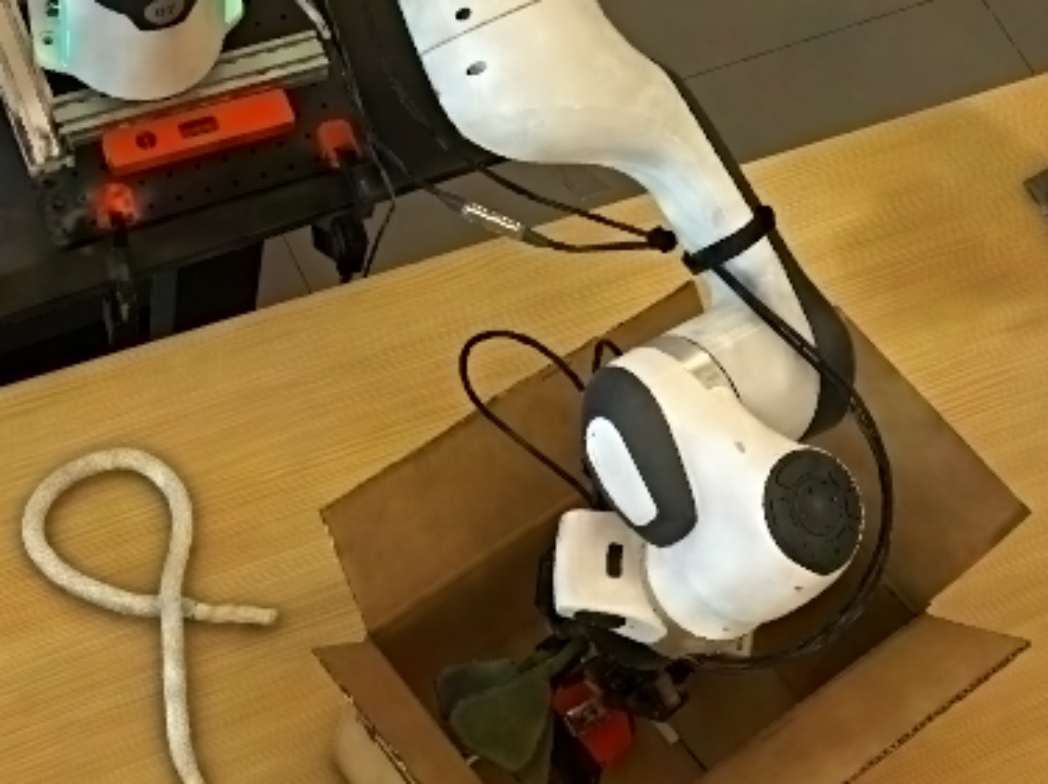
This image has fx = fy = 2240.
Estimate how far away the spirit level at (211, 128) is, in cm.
194.8
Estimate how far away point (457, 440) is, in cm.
150.5
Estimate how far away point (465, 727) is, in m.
1.498
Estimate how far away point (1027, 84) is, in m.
2.156
